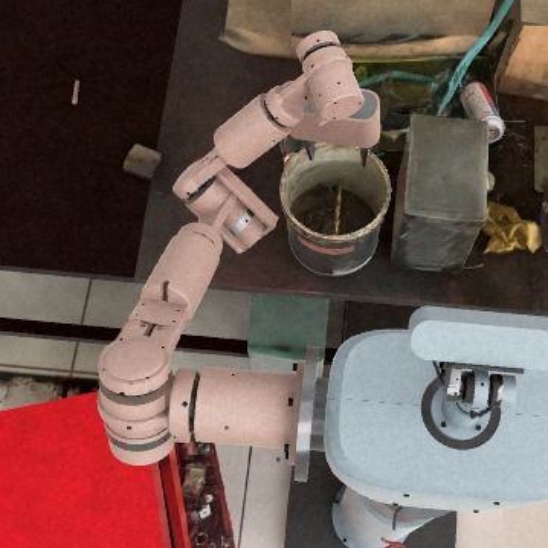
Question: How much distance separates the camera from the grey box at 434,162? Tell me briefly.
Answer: 1.50 m.

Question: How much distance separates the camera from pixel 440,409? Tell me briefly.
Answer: 0.99 m.

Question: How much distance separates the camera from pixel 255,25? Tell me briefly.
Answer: 1.88 m.

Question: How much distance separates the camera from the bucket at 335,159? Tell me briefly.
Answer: 1.62 m.

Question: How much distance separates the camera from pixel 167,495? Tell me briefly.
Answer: 1.81 m.

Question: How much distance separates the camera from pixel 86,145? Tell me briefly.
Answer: 1.80 m.

